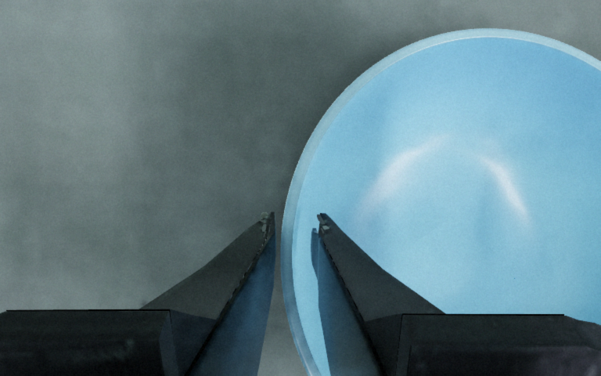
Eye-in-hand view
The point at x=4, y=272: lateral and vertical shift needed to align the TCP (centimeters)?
10.0 centimetres left, 2.6 centimetres down

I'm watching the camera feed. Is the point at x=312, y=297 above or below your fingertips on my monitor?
below

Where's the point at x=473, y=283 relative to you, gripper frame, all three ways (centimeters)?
6.9 centimetres right, 4.4 centimetres down, 3.3 centimetres forward

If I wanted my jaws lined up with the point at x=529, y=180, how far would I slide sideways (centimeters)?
9.0 centimetres right

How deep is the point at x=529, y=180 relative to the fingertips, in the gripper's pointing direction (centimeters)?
about 5.0 centimetres

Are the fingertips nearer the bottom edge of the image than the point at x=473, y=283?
no

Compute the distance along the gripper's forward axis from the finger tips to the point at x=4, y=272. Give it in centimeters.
about 1.5 centimetres

